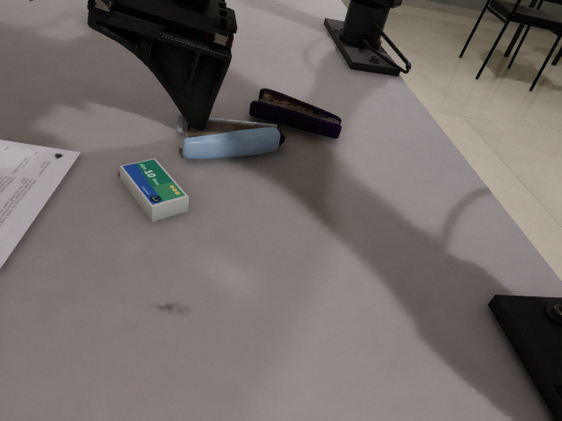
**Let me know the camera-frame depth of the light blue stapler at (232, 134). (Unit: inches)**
~14.6 in

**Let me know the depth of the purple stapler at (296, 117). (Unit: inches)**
~16.9 in

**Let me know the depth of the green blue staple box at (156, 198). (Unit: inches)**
~11.6 in

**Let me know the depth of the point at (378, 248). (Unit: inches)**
~12.6 in

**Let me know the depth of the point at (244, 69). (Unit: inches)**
~21.2 in

